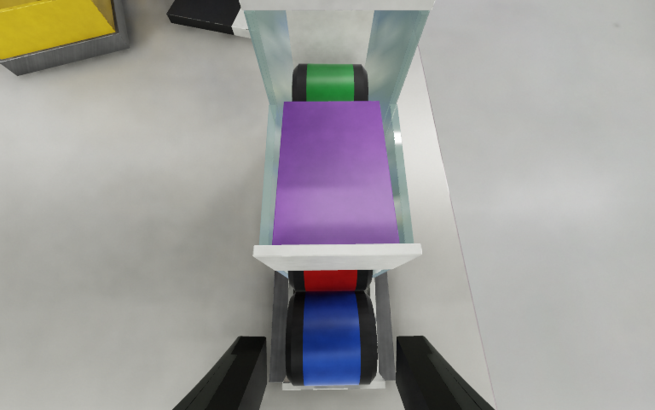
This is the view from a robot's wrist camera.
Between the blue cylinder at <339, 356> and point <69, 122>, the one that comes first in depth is the blue cylinder at <339, 356>.
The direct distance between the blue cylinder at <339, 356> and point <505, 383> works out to 1033 millimeters.
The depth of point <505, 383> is 842 millimeters.
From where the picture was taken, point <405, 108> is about 206 millimeters away.
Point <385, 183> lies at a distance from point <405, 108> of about 134 millimeters.
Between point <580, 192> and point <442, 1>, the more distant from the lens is point <442, 1>.
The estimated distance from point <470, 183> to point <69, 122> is 1136 millimeters.
